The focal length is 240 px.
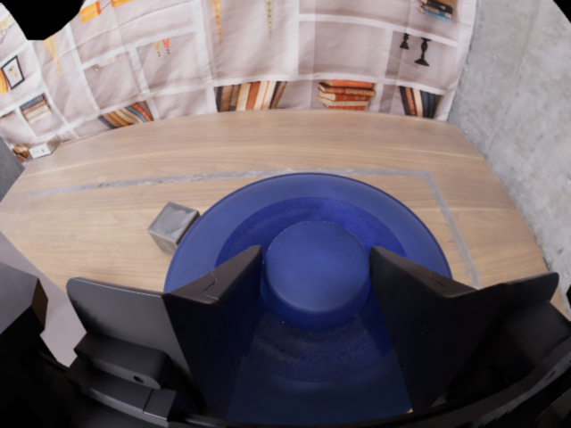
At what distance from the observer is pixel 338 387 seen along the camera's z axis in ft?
0.252

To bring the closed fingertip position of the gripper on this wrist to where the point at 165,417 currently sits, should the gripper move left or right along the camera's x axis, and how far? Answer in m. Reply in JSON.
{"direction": "left", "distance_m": 0.034}

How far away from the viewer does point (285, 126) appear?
0.530 meters

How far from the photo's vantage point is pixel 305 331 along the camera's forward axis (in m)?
0.095

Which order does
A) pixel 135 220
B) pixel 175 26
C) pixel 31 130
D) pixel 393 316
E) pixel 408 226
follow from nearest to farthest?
pixel 393 316, pixel 408 226, pixel 135 220, pixel 175 26, pixel 31 130

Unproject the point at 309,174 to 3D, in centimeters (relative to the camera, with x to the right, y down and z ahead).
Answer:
(1.6, -2.6, 16.1)

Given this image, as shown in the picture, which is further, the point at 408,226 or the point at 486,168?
the point at 486,168

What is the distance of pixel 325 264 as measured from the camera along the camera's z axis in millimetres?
98

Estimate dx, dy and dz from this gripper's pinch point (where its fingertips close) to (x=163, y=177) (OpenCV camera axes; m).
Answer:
(-0.245, -0.089, 0.316)

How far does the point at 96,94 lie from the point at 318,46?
1.968 ft

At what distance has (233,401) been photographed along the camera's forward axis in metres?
0.076

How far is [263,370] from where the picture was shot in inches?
3.25

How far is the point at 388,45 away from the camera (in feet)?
1.504

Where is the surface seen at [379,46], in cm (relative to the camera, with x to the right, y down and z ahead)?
(22.7, -40.3, 46.3)

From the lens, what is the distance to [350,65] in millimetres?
511

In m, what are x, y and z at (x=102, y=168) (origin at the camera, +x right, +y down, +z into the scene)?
(-0.438, -0.108, 0.463)

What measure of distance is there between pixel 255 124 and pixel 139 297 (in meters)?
0.554

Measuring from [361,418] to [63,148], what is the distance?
3.217ft

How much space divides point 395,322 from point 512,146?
0.579m

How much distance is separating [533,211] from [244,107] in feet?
2.399

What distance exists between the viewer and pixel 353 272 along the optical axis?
0.312ft

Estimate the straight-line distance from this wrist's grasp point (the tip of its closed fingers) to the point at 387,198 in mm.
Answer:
68

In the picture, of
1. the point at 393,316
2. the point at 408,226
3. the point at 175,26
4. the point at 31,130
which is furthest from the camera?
the point at 31,130

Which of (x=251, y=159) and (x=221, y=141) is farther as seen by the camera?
(x=221, y=141)

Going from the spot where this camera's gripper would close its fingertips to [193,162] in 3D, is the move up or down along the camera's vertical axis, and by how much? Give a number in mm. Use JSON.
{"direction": "up", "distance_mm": 121}

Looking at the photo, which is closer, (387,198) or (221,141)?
(387,198)

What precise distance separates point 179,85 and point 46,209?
0.458 meters
